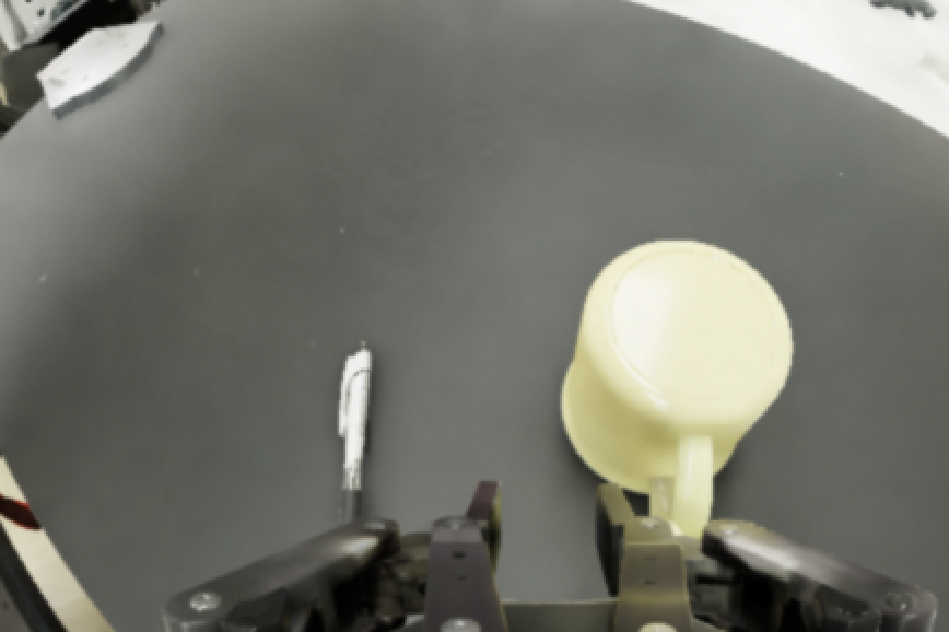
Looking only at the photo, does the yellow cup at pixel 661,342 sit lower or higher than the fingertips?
higher
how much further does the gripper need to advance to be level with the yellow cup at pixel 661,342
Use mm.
31 mm
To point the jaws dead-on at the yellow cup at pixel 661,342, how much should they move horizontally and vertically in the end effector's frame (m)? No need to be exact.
right: 0.04 m, up: 0.05 m
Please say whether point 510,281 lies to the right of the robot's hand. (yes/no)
no
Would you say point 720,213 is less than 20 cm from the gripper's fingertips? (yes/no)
no
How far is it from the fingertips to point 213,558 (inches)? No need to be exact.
8 in
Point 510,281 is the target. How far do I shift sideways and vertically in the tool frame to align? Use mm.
left: 21 mm, up: 86 mm
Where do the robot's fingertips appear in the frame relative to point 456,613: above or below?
above
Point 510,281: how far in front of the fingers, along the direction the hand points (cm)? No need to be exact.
15 cm
